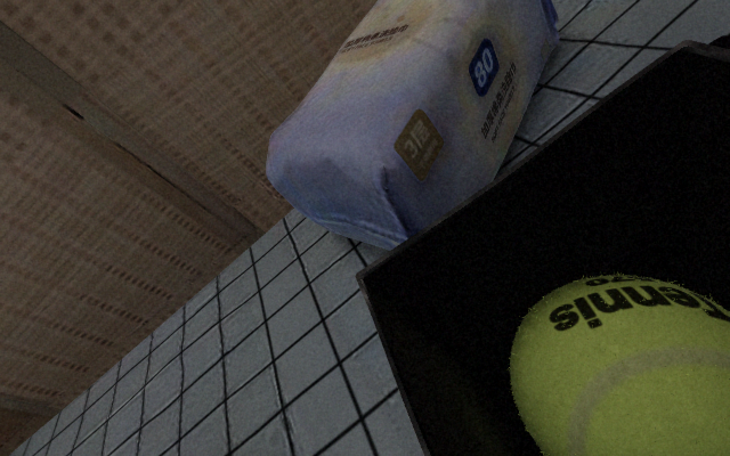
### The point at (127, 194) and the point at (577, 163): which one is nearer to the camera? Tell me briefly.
That's the point at (577, 163).

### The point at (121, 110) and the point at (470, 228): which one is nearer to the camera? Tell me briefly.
That's the point at (470, 228).

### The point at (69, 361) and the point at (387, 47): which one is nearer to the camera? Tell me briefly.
That's the point at (387, 47).

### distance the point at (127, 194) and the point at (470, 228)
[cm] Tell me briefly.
About 55.1 centimeters, straight-line.

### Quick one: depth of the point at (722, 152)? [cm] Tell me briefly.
8.7 centimeters, roughly.

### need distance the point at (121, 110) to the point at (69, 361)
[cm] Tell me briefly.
About 53.9 centimeters.

